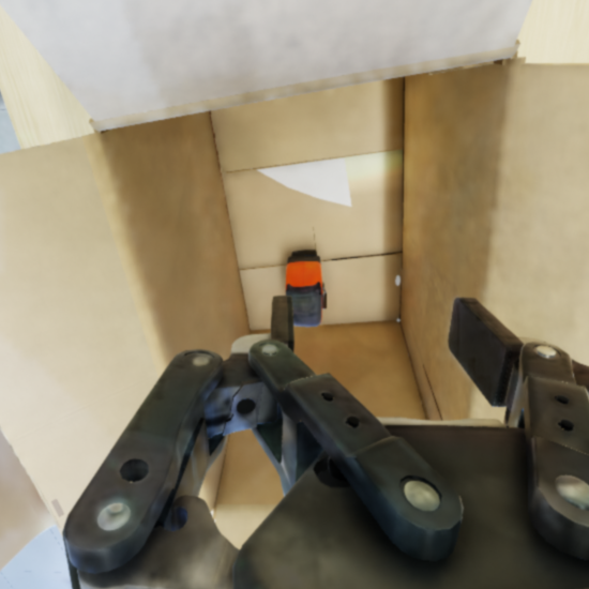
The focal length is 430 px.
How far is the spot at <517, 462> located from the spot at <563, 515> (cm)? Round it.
2 centimetres.

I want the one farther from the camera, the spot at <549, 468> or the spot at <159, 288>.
The spot at <159, 288>.

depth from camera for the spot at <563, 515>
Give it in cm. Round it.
7 centimetres.

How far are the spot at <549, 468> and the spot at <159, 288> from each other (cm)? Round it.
25 centimetres.

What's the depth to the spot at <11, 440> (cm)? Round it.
26 centimetres.

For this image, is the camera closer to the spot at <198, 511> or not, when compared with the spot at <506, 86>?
Yes.

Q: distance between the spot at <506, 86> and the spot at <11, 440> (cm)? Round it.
33 centimetres.

